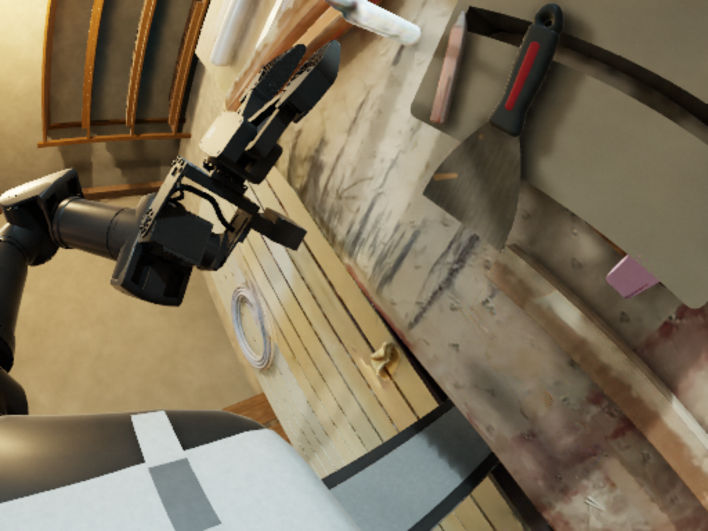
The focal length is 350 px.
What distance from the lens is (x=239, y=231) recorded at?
0.363m

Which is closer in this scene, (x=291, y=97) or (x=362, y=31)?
(x=291, y=97)

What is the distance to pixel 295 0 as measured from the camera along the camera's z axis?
482mm

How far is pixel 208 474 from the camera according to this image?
15.6 centimetres

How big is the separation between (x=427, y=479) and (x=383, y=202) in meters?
0.396

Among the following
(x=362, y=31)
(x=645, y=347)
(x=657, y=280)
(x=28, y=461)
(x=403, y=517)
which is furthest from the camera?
(x=362, y=31)

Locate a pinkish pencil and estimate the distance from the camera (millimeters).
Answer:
[441, 96], 301 millimeters

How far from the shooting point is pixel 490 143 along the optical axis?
0.900ft

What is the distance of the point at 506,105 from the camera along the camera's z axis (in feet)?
0.812

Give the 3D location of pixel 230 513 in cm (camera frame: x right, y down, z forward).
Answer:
(-6.3, 12.7, 13.9)

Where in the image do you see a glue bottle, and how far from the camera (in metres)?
(407, 36), 0.369 metres

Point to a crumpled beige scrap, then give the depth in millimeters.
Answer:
(385,349), 830 millimeters

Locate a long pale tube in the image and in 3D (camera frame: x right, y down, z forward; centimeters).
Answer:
(226, 47), at (-33.6, -57.2, 75.4)

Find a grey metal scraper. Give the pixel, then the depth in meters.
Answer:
(473, 174), 0.293 meters

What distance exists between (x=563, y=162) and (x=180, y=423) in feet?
1.109

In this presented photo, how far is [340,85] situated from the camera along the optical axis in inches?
20.06

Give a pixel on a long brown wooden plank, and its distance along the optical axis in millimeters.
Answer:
[646, 415], 224 millimeters

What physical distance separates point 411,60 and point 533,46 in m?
0.219

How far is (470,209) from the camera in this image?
0.301 meters

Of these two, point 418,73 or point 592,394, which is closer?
point 592,394

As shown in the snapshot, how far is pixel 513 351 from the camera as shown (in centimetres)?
36.2

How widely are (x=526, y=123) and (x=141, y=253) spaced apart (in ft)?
1.288

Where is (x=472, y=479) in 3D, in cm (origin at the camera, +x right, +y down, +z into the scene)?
(17.4, 31.4, 42.8)
